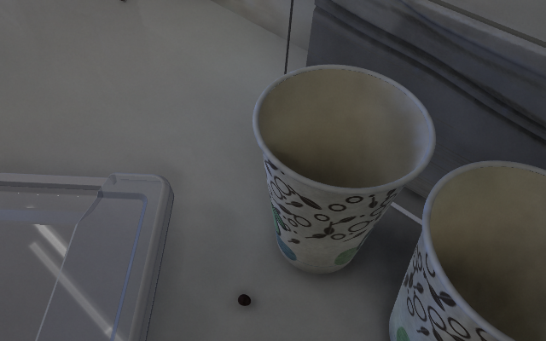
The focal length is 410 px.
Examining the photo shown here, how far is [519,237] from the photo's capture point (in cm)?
21.1

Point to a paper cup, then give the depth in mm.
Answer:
(329, 130), 259 mm

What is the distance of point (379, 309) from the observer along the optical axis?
0.260 metres

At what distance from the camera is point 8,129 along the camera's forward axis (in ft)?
1.125

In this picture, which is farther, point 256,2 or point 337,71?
point 256,2

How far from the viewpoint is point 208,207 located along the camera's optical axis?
30.2 centimetres

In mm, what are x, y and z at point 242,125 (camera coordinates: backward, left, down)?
(-357, 26, -39)

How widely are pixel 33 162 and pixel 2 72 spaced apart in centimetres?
12.9

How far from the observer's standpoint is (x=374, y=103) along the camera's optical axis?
235 mm

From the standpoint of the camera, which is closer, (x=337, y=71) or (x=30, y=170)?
(x=337, y=71)

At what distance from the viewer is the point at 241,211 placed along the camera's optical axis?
301 mm

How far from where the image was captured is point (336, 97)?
0.241 meters

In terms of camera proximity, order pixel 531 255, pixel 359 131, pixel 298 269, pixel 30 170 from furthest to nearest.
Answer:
pixel 30 170
pixel 298 269
pixel 359 131
pixel 531 255

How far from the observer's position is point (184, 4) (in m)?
0.476

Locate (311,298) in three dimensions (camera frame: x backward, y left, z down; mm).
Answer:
(-262, -25, 82)

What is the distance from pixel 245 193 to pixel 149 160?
0.083 meters

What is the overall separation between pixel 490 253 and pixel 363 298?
0.266 feet

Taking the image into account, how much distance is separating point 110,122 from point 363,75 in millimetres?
228
